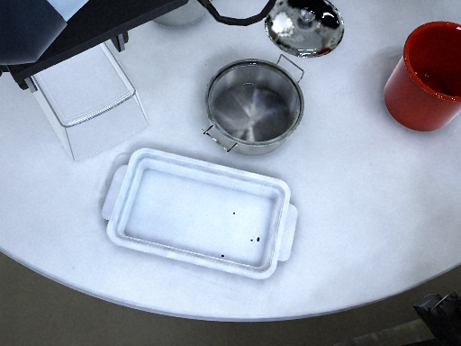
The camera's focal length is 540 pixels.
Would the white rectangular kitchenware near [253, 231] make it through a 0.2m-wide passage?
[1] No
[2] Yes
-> 2
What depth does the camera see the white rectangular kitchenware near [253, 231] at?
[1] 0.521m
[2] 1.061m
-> 1
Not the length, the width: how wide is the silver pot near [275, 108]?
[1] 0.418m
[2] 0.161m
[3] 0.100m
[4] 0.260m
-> 3
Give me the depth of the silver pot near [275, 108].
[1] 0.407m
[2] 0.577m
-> 2
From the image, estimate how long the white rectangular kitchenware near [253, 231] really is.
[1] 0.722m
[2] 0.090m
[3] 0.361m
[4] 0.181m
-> 4
